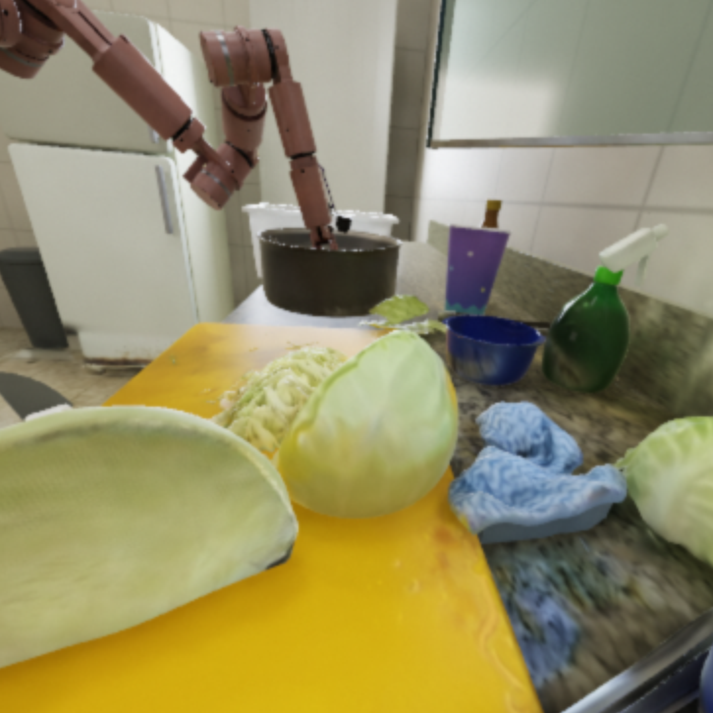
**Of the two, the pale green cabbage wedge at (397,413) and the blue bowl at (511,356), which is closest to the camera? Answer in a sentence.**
Between the blue bowl at (511,356) and the pale green cabbage wedge at (397,413), the nearer to the camera turns out to be the pale green cabbage wedge.

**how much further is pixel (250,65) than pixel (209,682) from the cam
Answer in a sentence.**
The depth offset of pixel (250,65) relative to pixel (209,682) is 15.0 in.

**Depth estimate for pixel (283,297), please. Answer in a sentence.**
Pixel (283,297) is at a depth of 24.7 in.

